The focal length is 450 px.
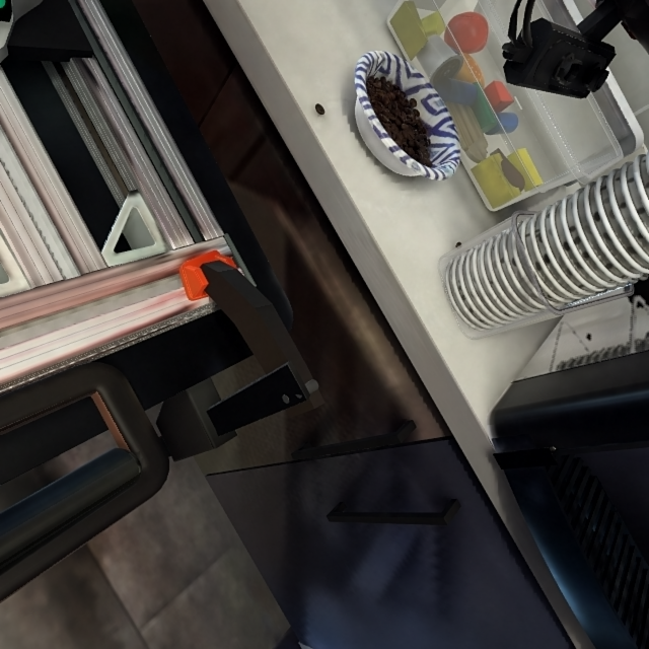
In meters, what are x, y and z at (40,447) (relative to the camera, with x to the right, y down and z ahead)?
(-0.144, 0.063, 0.229)

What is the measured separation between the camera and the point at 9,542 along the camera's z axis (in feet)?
0.60

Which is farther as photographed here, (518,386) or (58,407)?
(518,386)

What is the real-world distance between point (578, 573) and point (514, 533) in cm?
6.8

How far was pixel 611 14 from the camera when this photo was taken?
33.6 centimetres

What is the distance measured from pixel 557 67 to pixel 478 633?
0.64 meters

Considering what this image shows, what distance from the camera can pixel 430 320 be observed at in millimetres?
440

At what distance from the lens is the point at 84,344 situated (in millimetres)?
221

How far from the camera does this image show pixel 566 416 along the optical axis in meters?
0.38

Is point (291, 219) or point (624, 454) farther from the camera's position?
point (291, 219)

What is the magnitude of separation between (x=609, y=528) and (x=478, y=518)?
12.6 centimetres

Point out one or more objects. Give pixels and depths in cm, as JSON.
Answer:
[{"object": "stacked paper cup", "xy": [625, 244], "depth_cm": 34.3}, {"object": "patterned bowl", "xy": [376, 72], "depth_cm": 47.7}]

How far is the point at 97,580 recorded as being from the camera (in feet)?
3.04

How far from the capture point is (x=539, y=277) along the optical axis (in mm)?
397

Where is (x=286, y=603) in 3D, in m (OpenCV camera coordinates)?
(-0.083, 0.607, 0.981)

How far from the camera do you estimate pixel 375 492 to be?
61.1 centimetres

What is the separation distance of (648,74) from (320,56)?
0.58 meters

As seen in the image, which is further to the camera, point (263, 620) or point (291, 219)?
point (263, 620)
